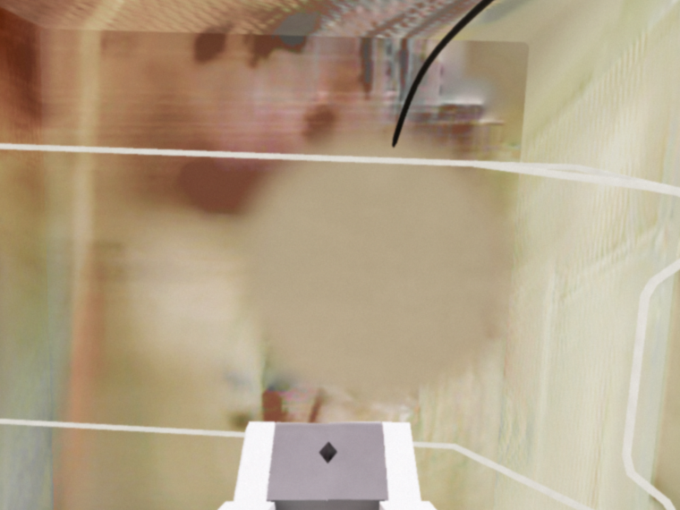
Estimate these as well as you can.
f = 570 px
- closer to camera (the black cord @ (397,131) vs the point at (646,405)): the point at (646,405)
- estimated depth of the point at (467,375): 72.4 centimetres
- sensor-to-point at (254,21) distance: 62.2 centimetres
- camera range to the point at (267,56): 68.3 centimetres
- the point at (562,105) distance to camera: 54.7 centimetres
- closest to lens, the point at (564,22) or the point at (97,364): the point at (564,22)
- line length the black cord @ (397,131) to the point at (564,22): 21.3 centimetres
